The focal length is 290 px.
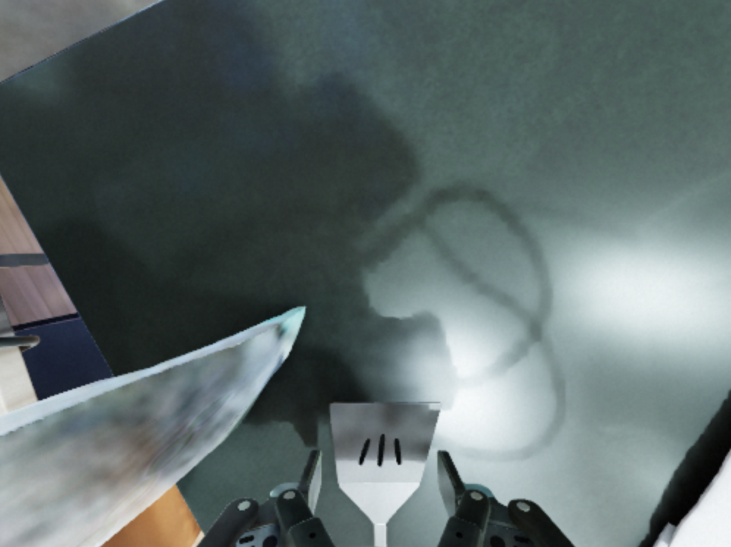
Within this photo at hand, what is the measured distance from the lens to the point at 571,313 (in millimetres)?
177

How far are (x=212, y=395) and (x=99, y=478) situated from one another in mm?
34

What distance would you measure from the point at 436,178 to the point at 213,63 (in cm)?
14.3

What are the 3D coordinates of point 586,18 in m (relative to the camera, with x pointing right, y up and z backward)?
(0.123, 0.142, -0.161)

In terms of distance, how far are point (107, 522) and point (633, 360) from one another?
274mm

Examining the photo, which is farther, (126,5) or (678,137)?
(126,5)

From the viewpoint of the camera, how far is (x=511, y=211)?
0.172m

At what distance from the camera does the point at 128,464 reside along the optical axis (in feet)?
0.295

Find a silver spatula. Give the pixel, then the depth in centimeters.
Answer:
(420,417), 13.7 centimeters

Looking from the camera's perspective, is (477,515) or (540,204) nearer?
(477,515)

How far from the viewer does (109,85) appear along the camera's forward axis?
0.170 m

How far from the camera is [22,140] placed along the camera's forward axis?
0.569ft

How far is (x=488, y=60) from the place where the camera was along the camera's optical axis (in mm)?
164

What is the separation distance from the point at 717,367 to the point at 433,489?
0.196 metres

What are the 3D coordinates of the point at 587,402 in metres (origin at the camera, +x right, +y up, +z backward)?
(0.143, -0.083, -0.182)

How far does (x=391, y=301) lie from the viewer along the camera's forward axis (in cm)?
17.8

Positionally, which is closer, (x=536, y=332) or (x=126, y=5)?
(x=536, y=332)

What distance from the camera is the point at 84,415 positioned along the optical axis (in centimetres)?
6.4
